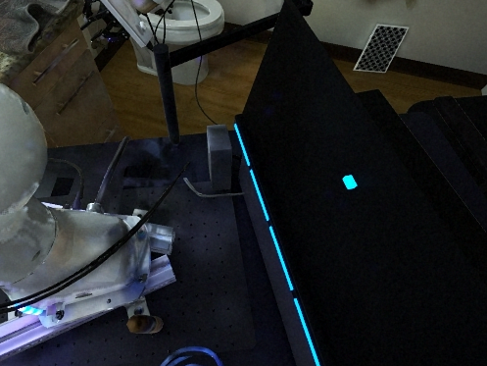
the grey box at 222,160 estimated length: 13.2 cm.
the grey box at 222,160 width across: 4.5 cm.
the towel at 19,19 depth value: 69.5 cm.
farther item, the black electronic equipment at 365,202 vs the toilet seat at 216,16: The toilet seat.
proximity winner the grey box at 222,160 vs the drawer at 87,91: The grey box.
